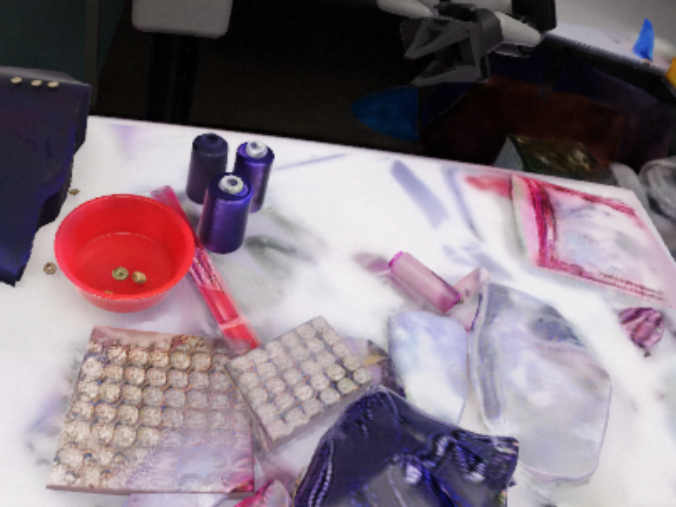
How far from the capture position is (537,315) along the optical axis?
0.77 metres

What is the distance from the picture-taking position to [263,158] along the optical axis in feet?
2.44

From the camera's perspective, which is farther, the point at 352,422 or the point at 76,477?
the point at 352,422

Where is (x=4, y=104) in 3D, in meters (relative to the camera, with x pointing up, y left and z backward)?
(0.182, 0.413, -0.663)

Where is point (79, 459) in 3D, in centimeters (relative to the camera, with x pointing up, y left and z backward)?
(-19.2, 23.2, -50.4)

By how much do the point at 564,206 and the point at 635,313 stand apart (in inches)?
9.44

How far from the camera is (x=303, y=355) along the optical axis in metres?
0.64

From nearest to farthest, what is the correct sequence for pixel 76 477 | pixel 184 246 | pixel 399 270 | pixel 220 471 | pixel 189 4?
pixel 76 477
pixel 220 471
pixel 184 246
pixel 399 270
pixel 189 4

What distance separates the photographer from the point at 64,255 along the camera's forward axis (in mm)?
625

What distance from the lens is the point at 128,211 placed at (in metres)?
0.70

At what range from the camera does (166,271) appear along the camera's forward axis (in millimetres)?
690

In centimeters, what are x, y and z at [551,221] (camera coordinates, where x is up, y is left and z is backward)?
(4.9, -35.1, -96.5)

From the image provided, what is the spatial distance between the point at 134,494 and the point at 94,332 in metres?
0.18

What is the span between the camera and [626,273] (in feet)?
3.05

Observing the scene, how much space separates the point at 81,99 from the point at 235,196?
257mm

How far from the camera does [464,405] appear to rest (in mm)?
658

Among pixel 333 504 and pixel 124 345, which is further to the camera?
pixel 124 345

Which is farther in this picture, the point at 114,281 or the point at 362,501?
the point at 114,281

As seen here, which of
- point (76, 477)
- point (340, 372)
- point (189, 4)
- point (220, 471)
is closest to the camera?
point (76, 477)

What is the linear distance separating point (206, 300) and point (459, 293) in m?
0.31

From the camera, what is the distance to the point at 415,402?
0.64 m

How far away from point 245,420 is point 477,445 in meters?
0.23

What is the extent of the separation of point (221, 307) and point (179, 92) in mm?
687
